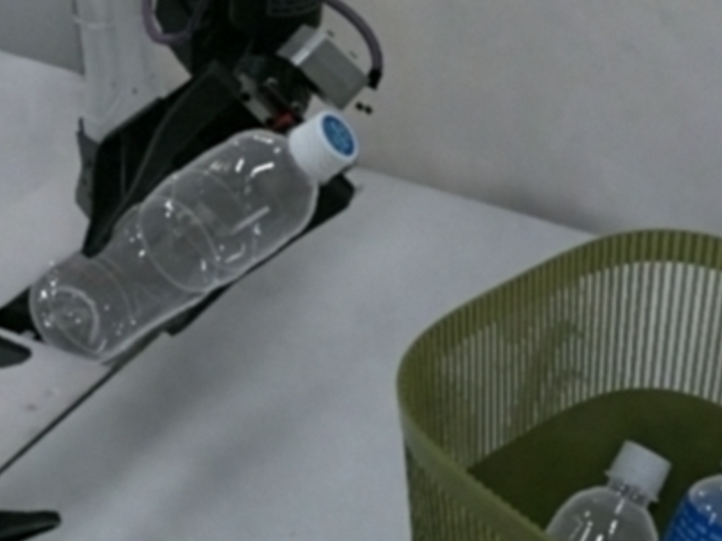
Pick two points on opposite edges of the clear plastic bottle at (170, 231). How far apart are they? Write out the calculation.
Actual span ≈ 6.0 cm
Endpoints: (147, 196), (209, 290)
Apparent span = sqrt((209 - 147)^2 + (290 - 196)^2) = 113 px
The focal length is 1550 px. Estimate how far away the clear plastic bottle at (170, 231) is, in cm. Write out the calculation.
Distance from the camera = focal length * actual span / apparent span = 1550 * 6.0 / 113 = 82.3 cm
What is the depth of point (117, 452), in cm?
113.9
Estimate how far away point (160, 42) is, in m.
0.958
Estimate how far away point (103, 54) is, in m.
1.200
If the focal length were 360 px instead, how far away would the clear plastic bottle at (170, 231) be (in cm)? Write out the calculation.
Distance from the camera = focal length * actual span / apparent span = 360 * 6.0 / 113 = 19.1 cm
